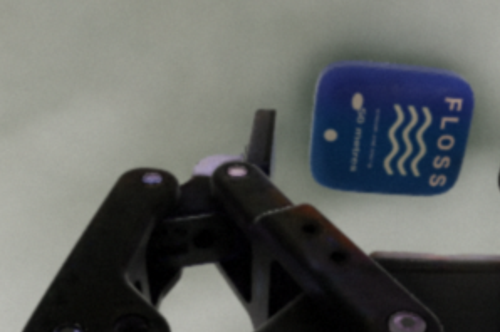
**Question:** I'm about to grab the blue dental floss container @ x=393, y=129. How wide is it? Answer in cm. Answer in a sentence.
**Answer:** The physical width of the blue dental floss container @ x=393, y=129 comes out to 5.1 centimetres.

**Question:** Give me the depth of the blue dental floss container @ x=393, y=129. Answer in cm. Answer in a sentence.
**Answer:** The blue dental floss container @ x=393, y=129 lies at roughly 16.8 centimetres from the camera.

